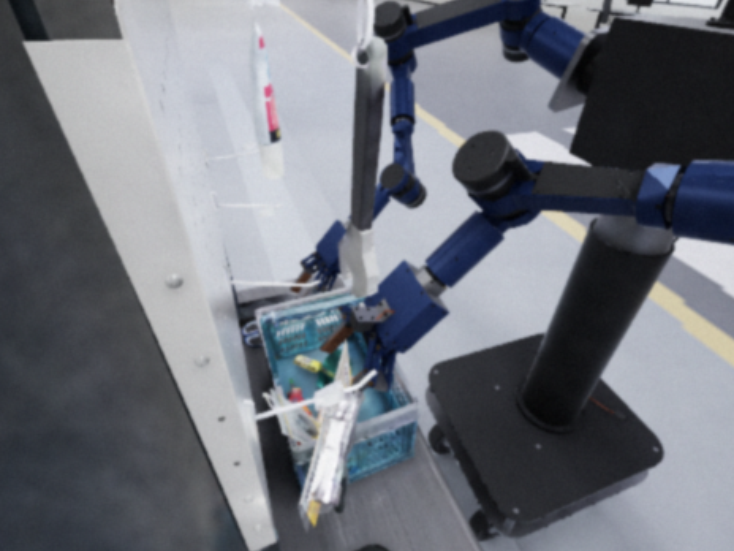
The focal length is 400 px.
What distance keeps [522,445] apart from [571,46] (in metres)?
0.966

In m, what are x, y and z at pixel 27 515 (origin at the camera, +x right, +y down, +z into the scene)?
(-0.084, 0.059, 0.105)

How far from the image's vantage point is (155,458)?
8.96 inches

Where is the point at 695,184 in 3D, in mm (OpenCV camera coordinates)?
(235, -66, 273)

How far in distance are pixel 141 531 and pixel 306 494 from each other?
144mm

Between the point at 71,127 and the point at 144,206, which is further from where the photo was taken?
the point at 144,206

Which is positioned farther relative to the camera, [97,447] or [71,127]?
[97,447]

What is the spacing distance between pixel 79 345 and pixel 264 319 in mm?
432

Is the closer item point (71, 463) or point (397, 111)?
point (71, 463)

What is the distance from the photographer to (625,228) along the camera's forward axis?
737mm

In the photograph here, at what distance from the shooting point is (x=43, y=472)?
4.54 inches

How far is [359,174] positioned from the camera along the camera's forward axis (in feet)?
0.702

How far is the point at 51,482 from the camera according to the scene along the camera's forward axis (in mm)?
118

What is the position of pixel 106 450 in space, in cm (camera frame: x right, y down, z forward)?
(-10.1, 6.8, 16.2)

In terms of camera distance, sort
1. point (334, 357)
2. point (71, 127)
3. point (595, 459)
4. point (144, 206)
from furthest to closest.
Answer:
point (595, 459)
point (334, 357)
point (144, 206)
point (71, 127)

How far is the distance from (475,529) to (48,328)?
4.312 feet

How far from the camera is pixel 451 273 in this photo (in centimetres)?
46.5

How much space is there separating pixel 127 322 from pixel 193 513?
16.0 cm

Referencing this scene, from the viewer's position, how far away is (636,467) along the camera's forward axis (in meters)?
1.028

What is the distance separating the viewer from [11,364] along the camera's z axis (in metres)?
0.110

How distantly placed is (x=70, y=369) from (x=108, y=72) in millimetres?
100

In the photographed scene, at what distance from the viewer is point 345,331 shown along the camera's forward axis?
0.563 meters

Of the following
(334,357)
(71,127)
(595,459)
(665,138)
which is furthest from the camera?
(595,459)
